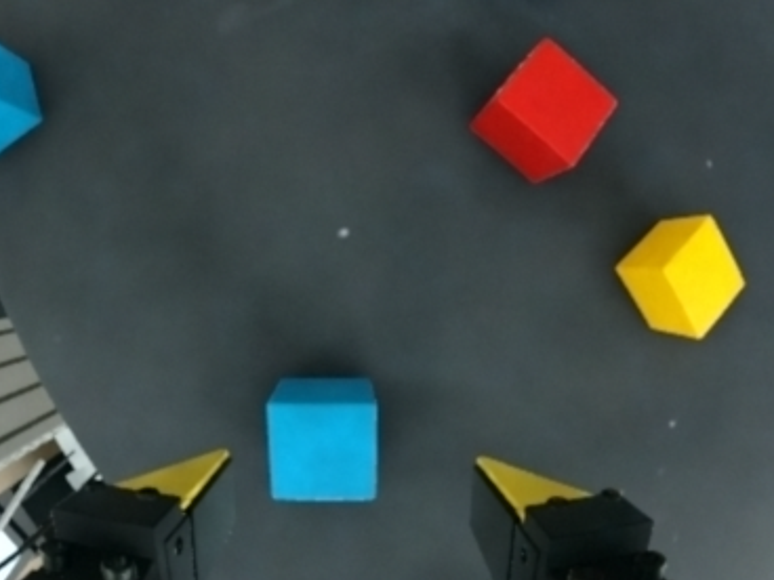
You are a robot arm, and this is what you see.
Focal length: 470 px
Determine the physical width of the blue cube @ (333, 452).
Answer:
30 millimeters
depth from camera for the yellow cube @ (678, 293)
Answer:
127 millimeters
